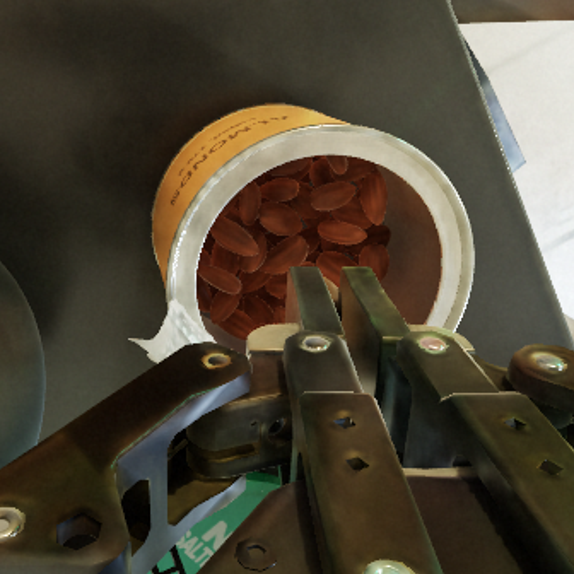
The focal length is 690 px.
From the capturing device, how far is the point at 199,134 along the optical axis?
22.4 centimetres

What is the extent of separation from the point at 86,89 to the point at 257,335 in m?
0.121

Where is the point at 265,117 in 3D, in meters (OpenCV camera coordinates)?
(-0.007, -0.051, 0.204)

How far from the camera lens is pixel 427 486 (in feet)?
0.320

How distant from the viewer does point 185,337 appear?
6.98 inches

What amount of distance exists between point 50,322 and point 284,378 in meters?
0.141

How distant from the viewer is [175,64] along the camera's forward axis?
21.9 cm

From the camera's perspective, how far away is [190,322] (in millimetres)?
182

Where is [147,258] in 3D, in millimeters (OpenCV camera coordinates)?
(-50, -10, 239)

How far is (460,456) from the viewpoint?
0.106 metres

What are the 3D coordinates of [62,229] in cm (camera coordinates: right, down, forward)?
(-7.8, -2.0, 22.8)

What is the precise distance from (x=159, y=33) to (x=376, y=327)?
0.130m

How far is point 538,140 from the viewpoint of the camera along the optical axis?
1.095 meters

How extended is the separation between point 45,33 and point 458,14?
548 millimetres

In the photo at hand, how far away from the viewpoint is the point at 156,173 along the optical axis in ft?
0.753

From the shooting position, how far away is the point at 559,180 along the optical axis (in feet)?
3.700

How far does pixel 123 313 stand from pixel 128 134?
0.212 feet

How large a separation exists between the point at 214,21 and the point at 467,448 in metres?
0.166
